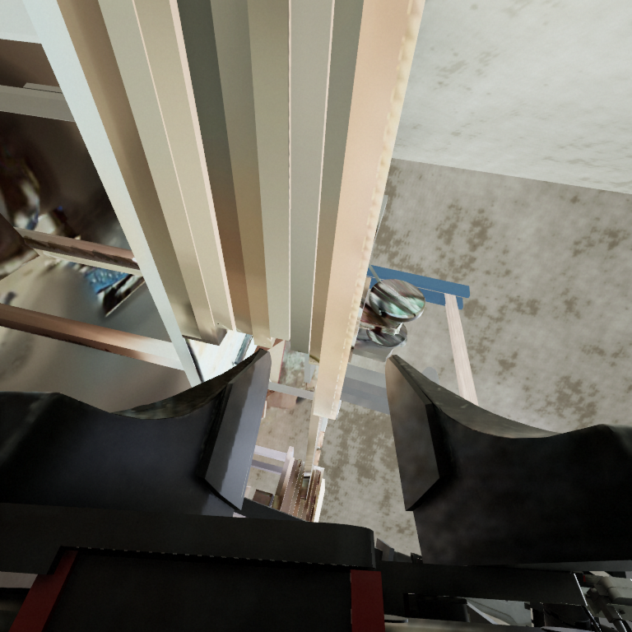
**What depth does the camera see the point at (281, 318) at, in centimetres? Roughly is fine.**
approximately 20 cm

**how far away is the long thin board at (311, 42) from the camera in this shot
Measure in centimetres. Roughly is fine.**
approximately 11 cm

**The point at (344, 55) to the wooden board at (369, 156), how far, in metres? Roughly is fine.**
approximately 0.05 m

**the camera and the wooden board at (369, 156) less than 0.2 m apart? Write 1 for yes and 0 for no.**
1

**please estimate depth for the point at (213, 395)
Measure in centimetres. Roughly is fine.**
approximately 9 cm

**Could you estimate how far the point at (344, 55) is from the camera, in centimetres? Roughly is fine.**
approximately 11 cm

